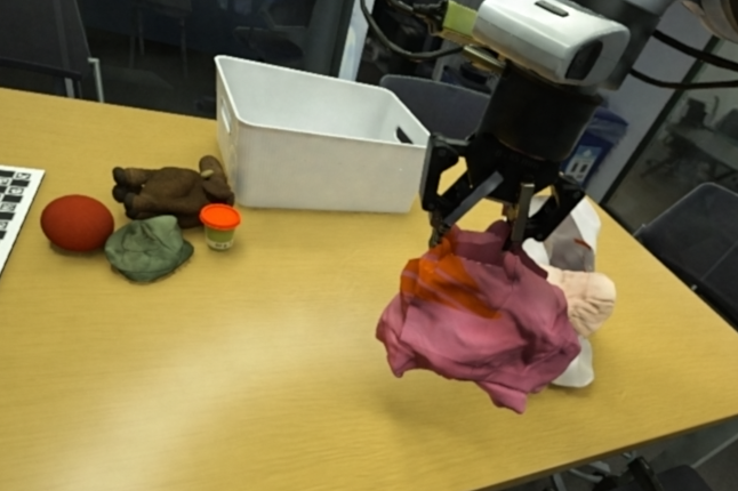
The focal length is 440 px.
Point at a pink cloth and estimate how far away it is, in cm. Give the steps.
Pixel: (513, 321)
Edge pixels: (425, 369), (546, 270)
Apparent span = √((546 − 425)² + (369 − 270)²) = 156 px
True span ≈ 15.4 cm
Depth = focal length × true span / apparent span = 440 × 15.4 / 156 = 43.4 cm
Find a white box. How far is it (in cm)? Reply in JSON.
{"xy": [346, 152], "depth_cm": 79.3}
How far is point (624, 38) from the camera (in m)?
0.266
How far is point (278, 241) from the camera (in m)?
0.760
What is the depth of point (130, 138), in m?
0.844
